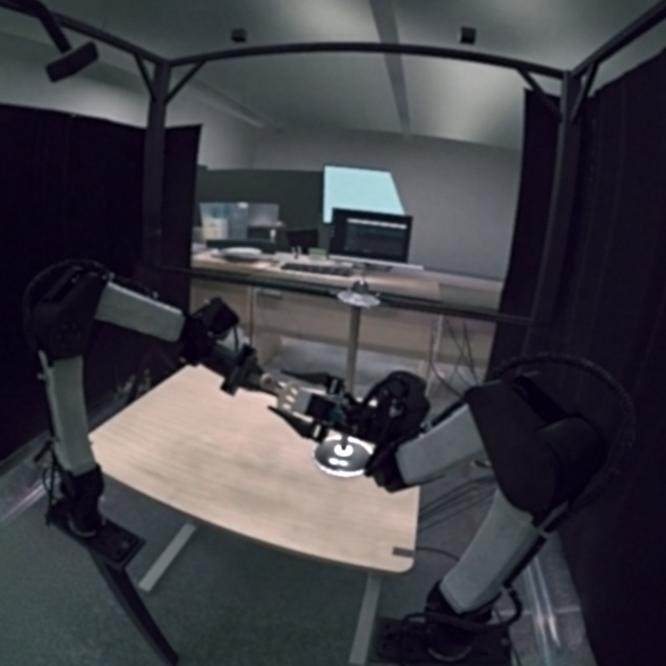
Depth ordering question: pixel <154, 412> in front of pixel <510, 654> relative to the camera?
no
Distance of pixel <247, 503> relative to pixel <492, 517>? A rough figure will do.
approximately 53 cm
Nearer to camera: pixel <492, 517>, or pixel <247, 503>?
pixel <492, 517>
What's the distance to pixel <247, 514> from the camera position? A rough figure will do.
approximately 66 cm
